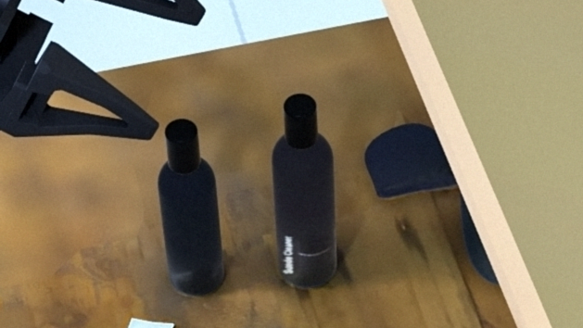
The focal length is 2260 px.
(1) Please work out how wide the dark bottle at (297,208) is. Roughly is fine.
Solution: Around 4 cm.
